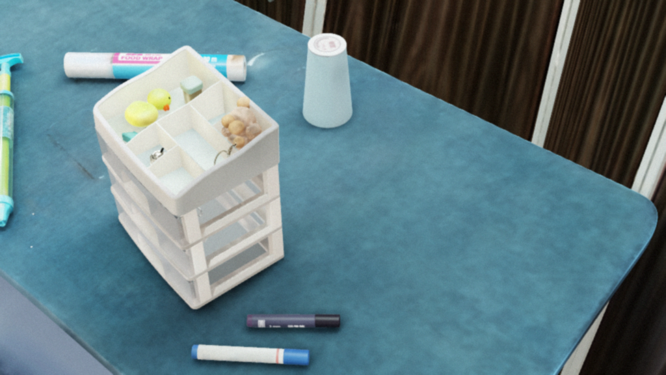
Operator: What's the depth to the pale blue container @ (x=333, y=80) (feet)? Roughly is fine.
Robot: 4 ft.
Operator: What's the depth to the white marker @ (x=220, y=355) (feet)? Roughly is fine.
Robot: 3 ft.
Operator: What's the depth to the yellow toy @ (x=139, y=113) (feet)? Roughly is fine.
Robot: 3 ft.
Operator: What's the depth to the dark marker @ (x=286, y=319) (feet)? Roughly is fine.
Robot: 3 ft.
